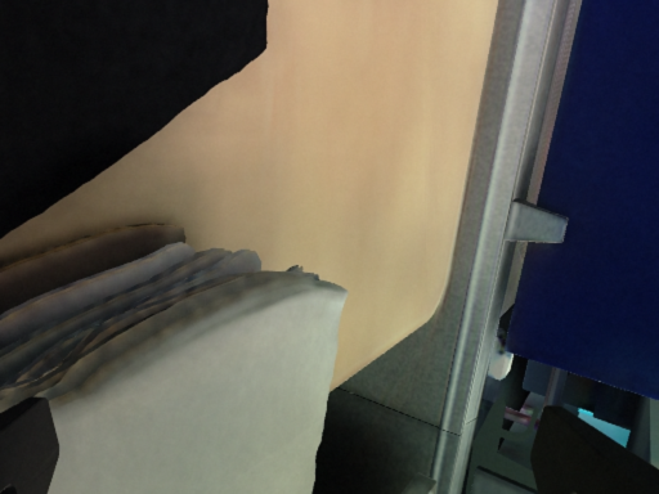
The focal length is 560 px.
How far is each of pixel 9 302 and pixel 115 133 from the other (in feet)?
0.263

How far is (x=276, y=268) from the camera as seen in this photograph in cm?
39.6

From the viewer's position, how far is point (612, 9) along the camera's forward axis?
2.160ft

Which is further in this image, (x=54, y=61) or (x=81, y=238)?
(x=81, y=238)

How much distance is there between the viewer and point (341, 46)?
402 millimetres

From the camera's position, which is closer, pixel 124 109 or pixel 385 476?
pixel 124 109

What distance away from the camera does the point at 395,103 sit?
502mm

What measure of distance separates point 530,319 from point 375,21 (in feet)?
1.583

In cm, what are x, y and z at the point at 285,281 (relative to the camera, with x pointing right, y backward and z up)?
(-2.0, -24.7, -1.5)

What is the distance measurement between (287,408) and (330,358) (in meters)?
0.032

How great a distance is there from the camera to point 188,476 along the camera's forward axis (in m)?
0.212

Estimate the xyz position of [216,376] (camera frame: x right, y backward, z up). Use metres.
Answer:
(-0.043, -0.213, -0.049)

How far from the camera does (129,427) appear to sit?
7.01 inches

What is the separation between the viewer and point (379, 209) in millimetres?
524

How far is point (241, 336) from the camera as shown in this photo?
22.2 centimetres

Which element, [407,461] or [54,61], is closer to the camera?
[54,61]

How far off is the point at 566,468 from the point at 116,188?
0.747 ft
